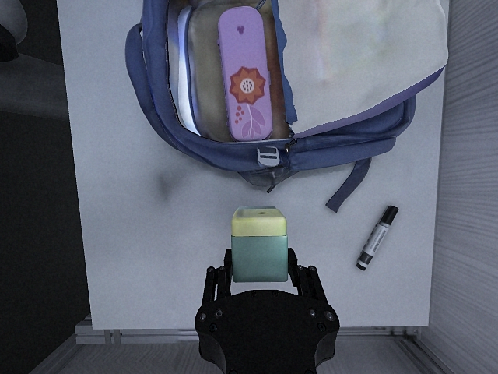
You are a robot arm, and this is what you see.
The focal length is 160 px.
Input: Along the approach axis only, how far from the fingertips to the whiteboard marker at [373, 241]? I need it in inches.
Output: 5.3
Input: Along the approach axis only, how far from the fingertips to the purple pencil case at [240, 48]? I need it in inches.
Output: 7.0
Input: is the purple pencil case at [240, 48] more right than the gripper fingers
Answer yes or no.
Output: no
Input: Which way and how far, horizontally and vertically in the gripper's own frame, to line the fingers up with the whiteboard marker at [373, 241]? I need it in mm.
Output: right by 238; down by 77
